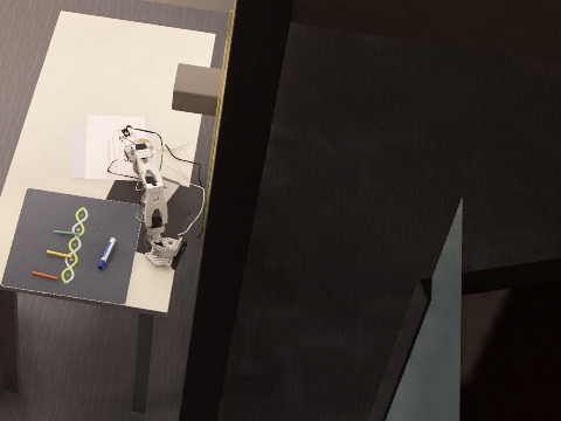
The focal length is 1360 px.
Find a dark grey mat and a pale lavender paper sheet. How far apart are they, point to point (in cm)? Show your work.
Dark grey mat: at (73, 211), depth ≈ 432.5 cm
Pale lavender paper sheet: at (77, 142), depth ≈ 450.5 cm
Difference in the image plane ≈ 22.9 cm
Depth difference = 450.5 - 432.5 = 18.0 cm
Distance = √(difference in the image plane² + depth difference²) = √(22.9² + 18.0²) = 29.1 cm
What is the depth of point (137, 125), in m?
4.568
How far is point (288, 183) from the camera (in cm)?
543.0
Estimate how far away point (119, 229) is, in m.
4.293
